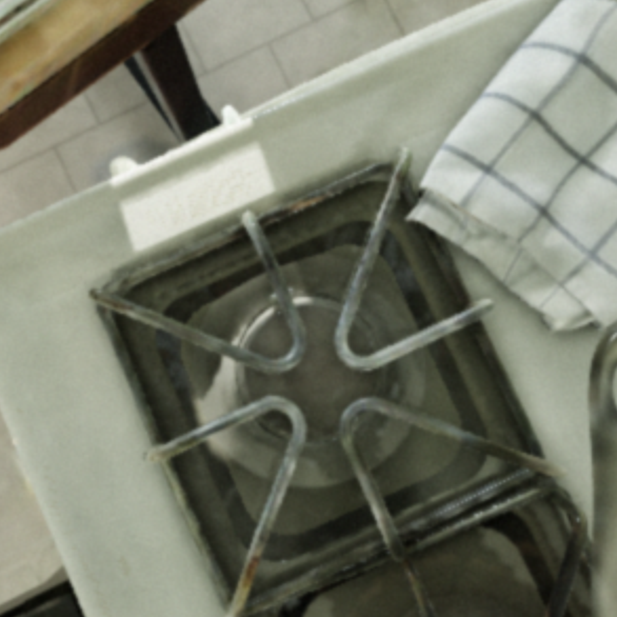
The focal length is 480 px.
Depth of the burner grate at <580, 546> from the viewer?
Approx. 26.0 cm

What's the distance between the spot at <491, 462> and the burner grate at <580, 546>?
Approx. 6.4 cm

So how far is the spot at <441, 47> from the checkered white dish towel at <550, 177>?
Approx. 10.3 cm

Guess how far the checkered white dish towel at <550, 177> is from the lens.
Approx. 29.0 cm

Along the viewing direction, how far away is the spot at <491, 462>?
Approx. 31.2 cm

